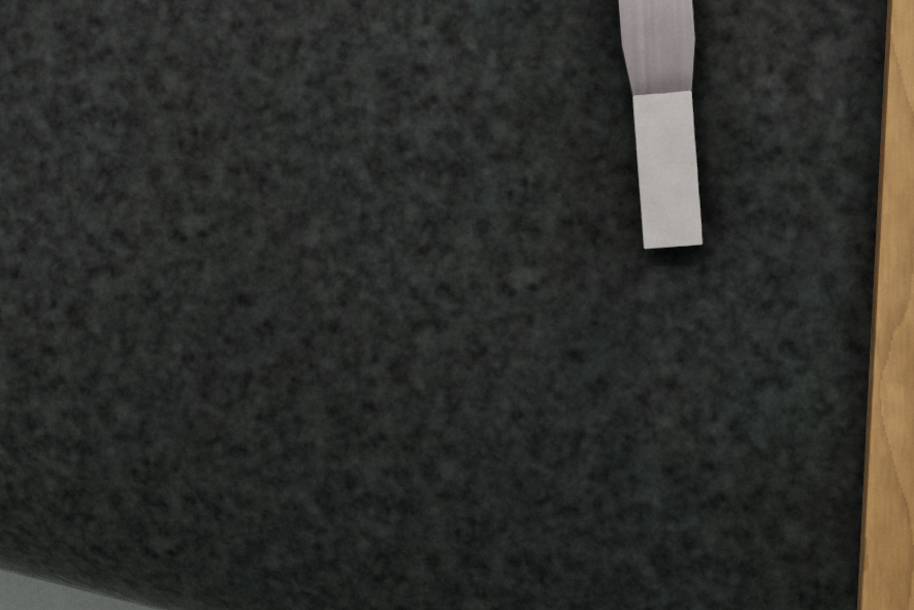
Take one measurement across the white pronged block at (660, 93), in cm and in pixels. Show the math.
True size ≈ 1.0 cm
Edges: (632, 95), (691, 91)
Size in the image = sqrt((691 - 632)^2 + (95 - 91)^2) = 59 px
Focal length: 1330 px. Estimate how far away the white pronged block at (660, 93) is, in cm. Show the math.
Depth = focal length * true size / size in the image = 1330 * 1.0 / 59 = 22.5 cm
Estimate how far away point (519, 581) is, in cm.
24.0
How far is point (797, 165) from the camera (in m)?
0.232
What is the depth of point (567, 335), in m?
0.237
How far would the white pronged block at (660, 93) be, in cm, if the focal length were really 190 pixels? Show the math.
Depth = focal length * true size / size in the image = 190 * 1.0 / 59 = 3.2 cm
